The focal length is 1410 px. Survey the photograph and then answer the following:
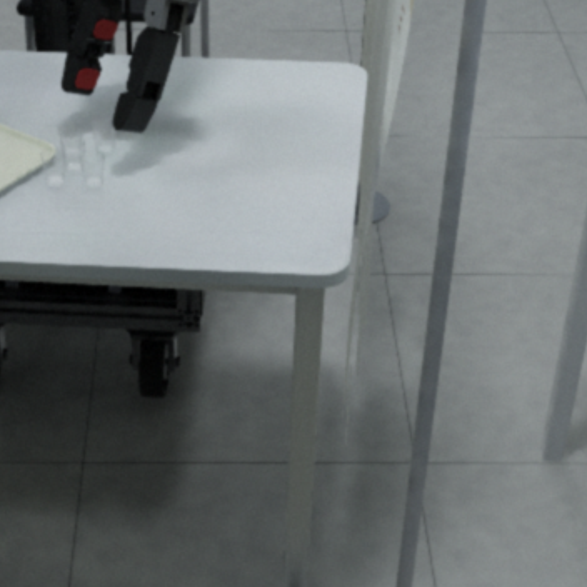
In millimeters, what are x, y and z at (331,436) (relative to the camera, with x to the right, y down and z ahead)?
(69, 264, 2612)

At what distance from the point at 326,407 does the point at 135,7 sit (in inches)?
38.25

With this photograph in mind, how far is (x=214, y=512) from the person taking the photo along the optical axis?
7.991 feet

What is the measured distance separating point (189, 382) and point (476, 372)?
562 mm

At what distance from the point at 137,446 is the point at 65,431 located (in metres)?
0.140

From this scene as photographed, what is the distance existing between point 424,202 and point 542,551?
111.2 cm

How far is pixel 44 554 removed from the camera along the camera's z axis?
233.9cm

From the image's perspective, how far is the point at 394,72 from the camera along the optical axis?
1980mm

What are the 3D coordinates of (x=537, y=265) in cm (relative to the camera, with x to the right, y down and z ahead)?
(52.9, -5.9, 309.3)

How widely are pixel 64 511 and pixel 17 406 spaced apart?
0.303 meters

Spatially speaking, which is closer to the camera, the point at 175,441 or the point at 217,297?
the point at 175,441

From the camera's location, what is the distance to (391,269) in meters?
3.063

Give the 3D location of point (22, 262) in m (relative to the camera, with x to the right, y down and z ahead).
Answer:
(-0.334, -0.038, 1.735)

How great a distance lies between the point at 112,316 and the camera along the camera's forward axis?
247.2 cm

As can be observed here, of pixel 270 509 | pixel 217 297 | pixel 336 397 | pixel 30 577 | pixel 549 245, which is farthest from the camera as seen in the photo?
pixel 549 245

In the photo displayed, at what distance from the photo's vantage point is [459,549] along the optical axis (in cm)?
238.7

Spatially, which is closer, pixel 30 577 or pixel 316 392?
pixel 316 392

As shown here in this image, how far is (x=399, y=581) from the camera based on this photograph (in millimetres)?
1922

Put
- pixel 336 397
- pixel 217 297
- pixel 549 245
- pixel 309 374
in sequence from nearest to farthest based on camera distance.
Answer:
pixel 309 374 < pixel 336 397 < pixel 217 297 < pixel 549 245

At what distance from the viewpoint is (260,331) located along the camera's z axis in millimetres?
2866

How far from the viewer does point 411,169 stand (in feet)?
11.191

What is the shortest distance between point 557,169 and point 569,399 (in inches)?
42.11

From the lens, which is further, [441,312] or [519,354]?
[519,354]
